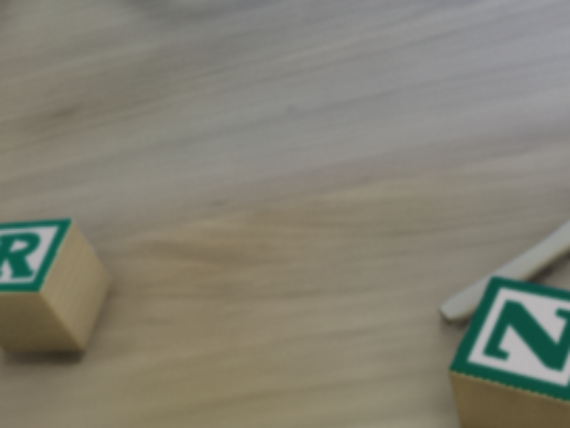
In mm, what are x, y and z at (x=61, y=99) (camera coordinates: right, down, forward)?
(-93, -47, 361)

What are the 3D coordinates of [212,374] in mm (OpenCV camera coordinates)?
(-20, 45, 233)

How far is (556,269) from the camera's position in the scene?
0.227 m

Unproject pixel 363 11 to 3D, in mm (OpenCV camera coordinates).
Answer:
(32, -80, 347)

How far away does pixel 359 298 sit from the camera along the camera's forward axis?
0.782ft

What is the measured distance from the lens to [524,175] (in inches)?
10.09

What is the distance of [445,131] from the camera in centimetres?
28.1

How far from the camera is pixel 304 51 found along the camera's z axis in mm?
338

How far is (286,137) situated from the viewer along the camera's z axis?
30.2 centimetres

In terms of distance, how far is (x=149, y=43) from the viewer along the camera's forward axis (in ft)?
1.230

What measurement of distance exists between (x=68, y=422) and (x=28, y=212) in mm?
102

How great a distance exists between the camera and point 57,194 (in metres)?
0.314

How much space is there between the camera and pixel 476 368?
0.177 metres
